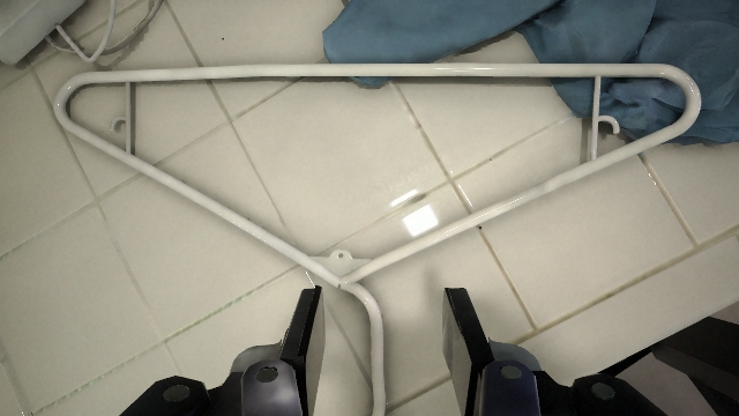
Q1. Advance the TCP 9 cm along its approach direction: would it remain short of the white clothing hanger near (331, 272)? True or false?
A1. true

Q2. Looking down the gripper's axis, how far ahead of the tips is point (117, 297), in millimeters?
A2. About 145 mm along the axis.

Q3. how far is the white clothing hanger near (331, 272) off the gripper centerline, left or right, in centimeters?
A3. For the white clothing hanger near (331, 272): 2.9 cm left.

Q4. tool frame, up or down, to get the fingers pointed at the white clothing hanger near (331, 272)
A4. In the end effector's frame, the vertical direction toward the white clothing hanger near (331, 272) is down.

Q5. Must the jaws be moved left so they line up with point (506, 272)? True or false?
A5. false

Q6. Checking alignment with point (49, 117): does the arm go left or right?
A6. The answer is left.

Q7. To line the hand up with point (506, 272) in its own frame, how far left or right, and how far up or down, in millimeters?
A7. The sideways and vertical offset from the gripper's axis to point (506, 272) is 84 mm right and 57 mm down.

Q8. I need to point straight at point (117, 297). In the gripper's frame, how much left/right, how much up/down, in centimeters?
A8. The in-plane displacement from the gripper axis to point (117, 297) amounts to 18.1 cm left and 8.5 cm down.

